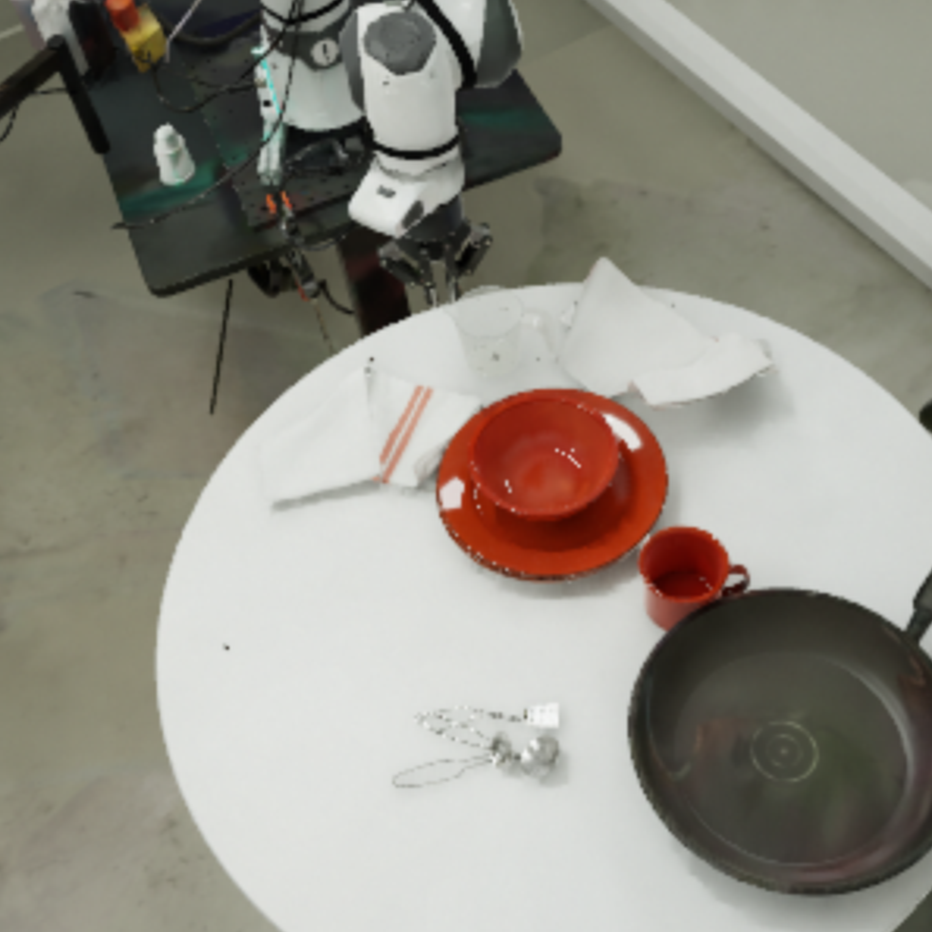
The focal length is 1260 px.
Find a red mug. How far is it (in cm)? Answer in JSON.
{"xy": [685, 566], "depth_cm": 135.8}
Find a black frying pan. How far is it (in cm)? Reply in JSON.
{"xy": [776, 682], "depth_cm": 128.3}
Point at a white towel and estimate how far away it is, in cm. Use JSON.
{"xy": [676, 365], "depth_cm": 148.4}
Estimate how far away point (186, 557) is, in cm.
143.7
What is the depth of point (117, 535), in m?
2.368
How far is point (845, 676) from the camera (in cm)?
128.0
